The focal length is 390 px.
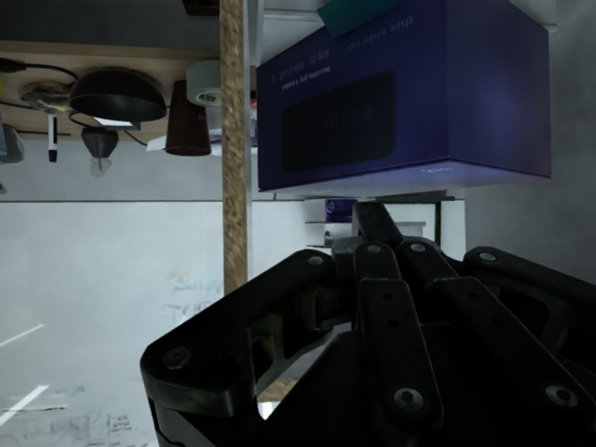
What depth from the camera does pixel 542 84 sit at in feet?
0.887

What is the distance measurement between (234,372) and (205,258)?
1.260m

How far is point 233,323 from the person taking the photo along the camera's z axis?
87mm

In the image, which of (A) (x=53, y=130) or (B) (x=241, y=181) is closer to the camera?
(B) (x=241, y=181)

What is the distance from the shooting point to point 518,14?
247 mm

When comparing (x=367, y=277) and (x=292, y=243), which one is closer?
(x=367, y=277)

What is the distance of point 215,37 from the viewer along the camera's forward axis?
4.319 ft

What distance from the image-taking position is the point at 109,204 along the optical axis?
4.117 feet

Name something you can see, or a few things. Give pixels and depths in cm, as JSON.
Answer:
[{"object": "dark cup", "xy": [192, 128], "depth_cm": 74.3}, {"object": "black bowl", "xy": [131, 98], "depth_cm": 80.9}, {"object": "dark blue box", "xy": [388, 116], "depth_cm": 22.4}]

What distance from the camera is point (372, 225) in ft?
0.453

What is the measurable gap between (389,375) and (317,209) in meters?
1.293

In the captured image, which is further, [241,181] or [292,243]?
[292,243]

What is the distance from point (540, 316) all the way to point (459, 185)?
21.7 centimetres

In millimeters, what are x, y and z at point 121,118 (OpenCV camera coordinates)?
(-368, -219, 818)

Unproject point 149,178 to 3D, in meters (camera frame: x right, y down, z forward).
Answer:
(-0.483, -0.145, 1.276)

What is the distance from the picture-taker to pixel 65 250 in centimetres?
123.2

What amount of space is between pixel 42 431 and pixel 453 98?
151.2cm

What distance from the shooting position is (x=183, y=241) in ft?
4.224
